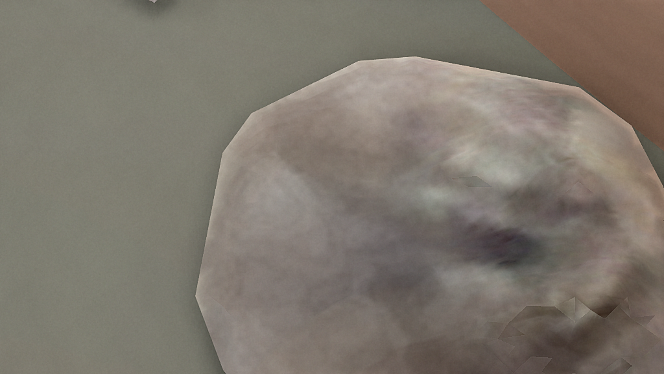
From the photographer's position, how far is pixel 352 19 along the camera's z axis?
570mm

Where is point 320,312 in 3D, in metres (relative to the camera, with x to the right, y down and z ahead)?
(-0.003, 0.028, 0.439)

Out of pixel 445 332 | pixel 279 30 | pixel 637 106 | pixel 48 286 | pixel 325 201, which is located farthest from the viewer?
pixel 279 30

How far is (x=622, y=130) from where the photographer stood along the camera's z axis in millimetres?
492

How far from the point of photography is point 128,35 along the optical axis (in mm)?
570

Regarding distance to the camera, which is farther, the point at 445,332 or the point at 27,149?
the point at 27,149

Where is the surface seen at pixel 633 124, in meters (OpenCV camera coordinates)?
(0.082, -0.017, 0.529)

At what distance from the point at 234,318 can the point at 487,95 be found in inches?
3.80

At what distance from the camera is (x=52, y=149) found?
534 millimetres

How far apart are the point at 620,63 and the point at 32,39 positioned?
0.171 m

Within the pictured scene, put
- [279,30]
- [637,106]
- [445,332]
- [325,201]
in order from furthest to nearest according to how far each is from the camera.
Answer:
[279,30] → [637,106] → [325,201] → [445,332]

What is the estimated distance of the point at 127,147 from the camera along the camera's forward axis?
0.533m

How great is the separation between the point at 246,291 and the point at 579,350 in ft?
0.258

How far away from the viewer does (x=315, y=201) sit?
1.523 ft

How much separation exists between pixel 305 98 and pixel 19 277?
0.087 m

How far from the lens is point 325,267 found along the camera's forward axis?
452mm

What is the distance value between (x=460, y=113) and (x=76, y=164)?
0.358 ft

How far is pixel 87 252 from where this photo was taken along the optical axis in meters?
0.503

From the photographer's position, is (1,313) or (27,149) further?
(27,149)

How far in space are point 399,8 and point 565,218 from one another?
0.450ft

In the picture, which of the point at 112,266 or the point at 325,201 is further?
the point at 112,266

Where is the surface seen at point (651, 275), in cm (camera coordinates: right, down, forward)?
(7.3, 2.0, 44.4)

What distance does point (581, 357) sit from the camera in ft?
1.399
